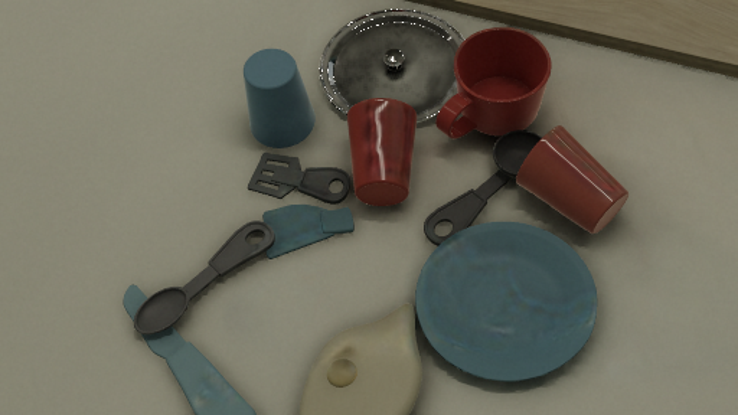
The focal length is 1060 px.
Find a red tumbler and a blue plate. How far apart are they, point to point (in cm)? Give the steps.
Red tumbler: at (575, 188), depth ≈ 59.2 cm
Blue plate: at (489, 316), depth ≈ 58.7 cm
Offset across the image ≈ 8.6 cm
Depth offset = 59.2 - 58.7 = 0.5 cm
Total distance = √(offset across the image² + depth offset²) = √(8.6² + 0.5²) = 8.6 cm
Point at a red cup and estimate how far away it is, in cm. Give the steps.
Location: (489, 65)
Edges: (482, 132), (513, 27)
Size in the image = √((513 - 482)² + (132 - 27)²) = 109 px
True size ≈ 6.7 cm
Depth = focal length × true size / size in the image = 1060 × 6.7 / 109 = 65.2 cm
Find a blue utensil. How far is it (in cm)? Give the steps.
Location: (208, 384)
Edges: (181, 390), (211, 363)
Size in the image = √((211 - 181)² + (390 - 363)²) = 40 px
True size ≈ 2.1 cm
Depth = focal length × true size / size in the image = 1060 × 2.1 / 40 = 55.6 cm
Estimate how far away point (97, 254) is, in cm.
63.4
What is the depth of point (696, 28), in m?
0.676
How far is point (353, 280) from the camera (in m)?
0.610
